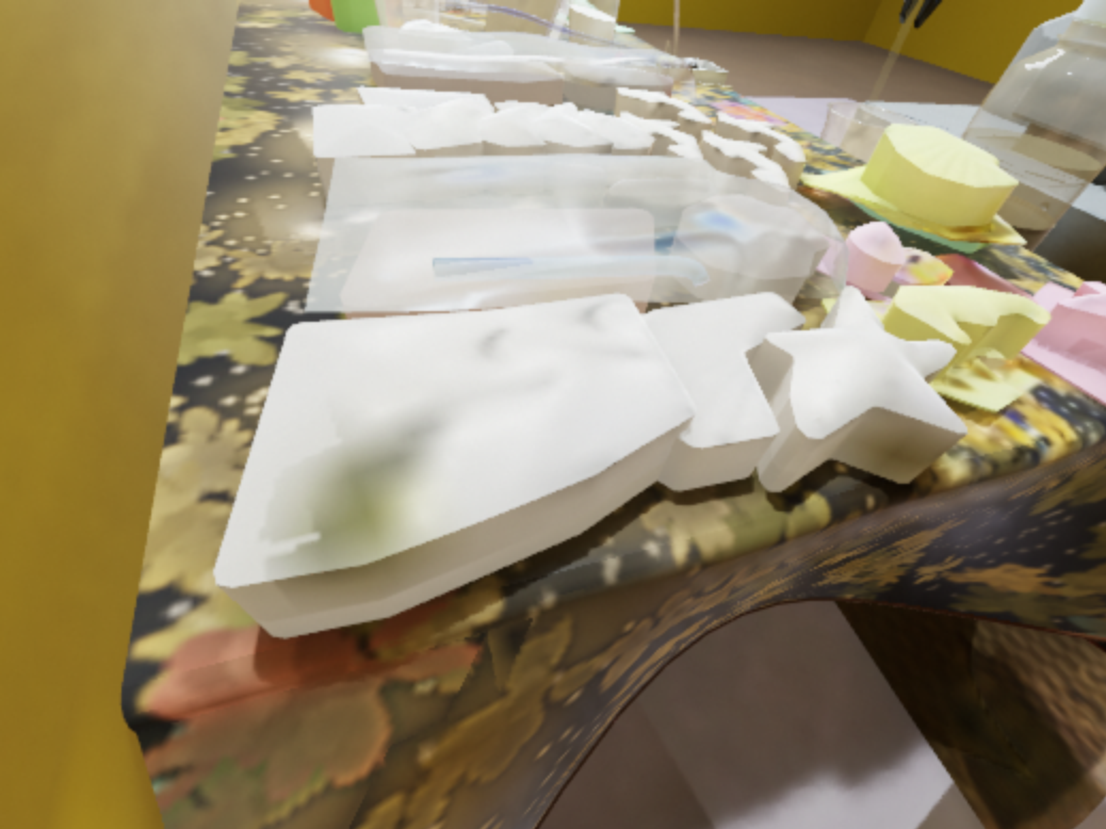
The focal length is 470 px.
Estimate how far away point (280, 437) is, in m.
0.087
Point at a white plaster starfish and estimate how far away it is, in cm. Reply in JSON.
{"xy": [798, 395], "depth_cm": 11.5}
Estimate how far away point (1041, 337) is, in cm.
18.8
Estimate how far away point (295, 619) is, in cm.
8.2
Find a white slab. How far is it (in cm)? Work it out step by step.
Position in the image: (491, 399)
Edges: (237, 492), (692, 398)
Apparent span = √((692 - 237)² + (492 - 398)²) = 465 px
Physical span ≈ 9.1 cm
Depth = focal length · physical span / apparent span = 470 · 9.1 / 465 = 9.2 cm
